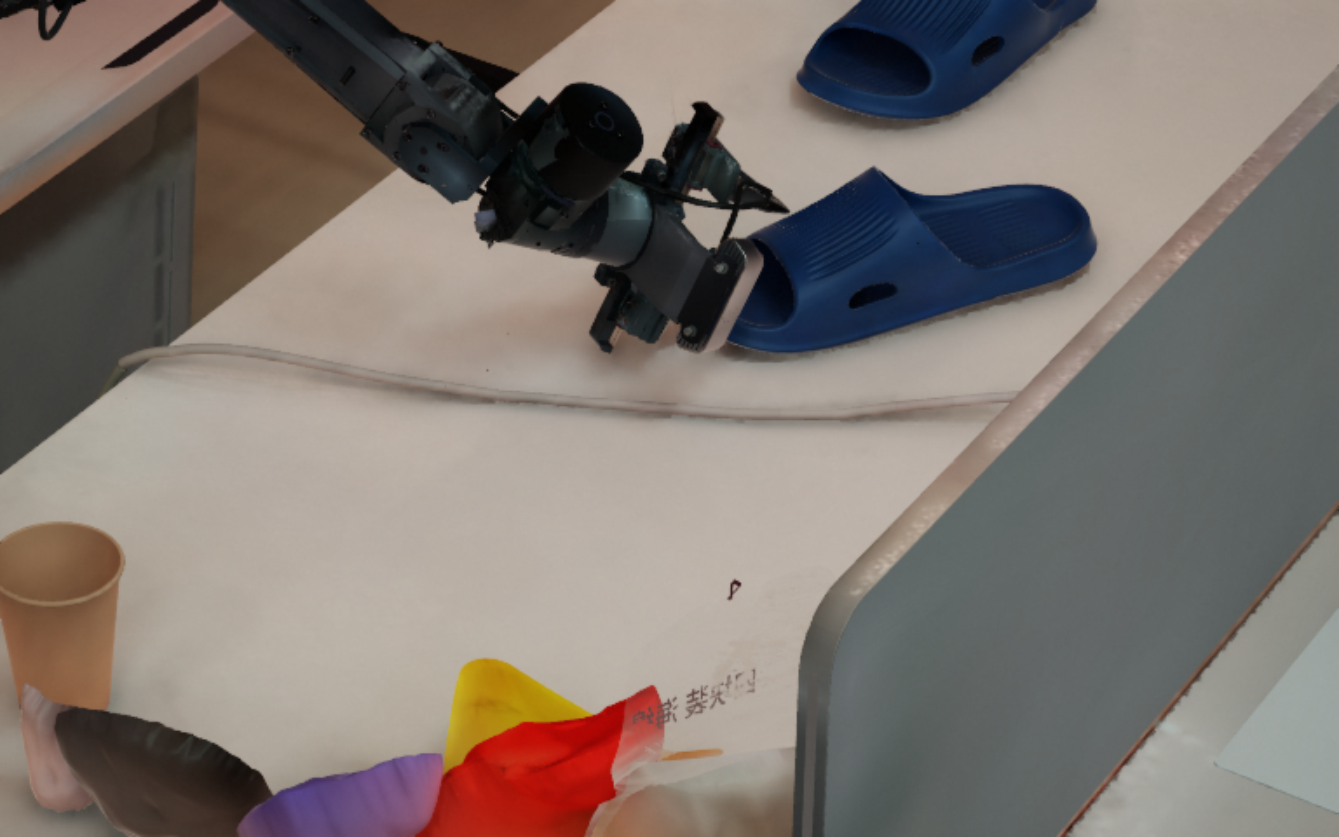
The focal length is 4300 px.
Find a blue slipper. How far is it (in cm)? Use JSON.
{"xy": [1017, 239], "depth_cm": 285.2}
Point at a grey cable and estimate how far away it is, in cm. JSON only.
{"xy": [816, 414], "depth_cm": 271.6}
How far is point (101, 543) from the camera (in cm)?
243.9
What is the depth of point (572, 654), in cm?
252.0
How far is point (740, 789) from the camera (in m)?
2.217
